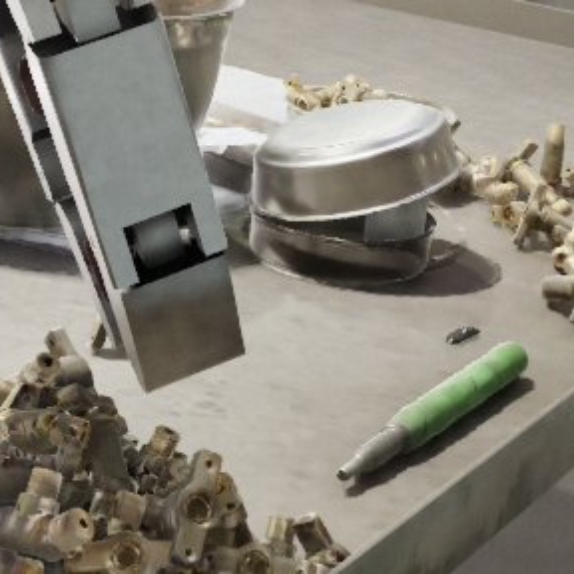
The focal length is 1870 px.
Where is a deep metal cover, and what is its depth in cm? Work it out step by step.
Pixel: (381, 150)
Opposite edges: (253, 179), (452, 139)
Size in the image = √((452 - 253)² + (179 - 139)²) = 203 px
Physical size ≈ 9.9 cm
Depth = focal length · physical size / size in the image = 1870 · 9.9 / 203 = 91.2 cm
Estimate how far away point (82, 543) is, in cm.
53.2
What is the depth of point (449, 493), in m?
0.621
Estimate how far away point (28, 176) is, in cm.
88.0
